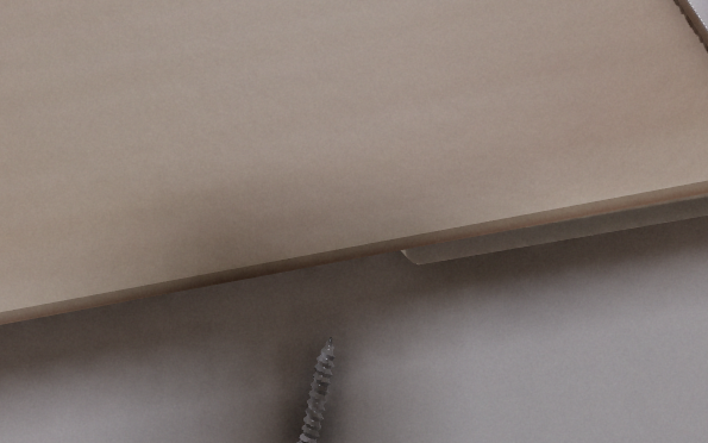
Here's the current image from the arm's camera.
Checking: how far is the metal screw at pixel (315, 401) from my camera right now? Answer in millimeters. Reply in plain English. About 121 millimeters.
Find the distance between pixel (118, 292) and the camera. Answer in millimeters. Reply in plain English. 62 millimeters.
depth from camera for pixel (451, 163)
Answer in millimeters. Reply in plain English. It's roughly 61 millimeters from the lens.
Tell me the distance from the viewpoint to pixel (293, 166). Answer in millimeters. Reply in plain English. Roughly 61 millimeters from the viewpoint.
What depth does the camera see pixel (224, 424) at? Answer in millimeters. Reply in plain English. Estimated at 125 millimeters.
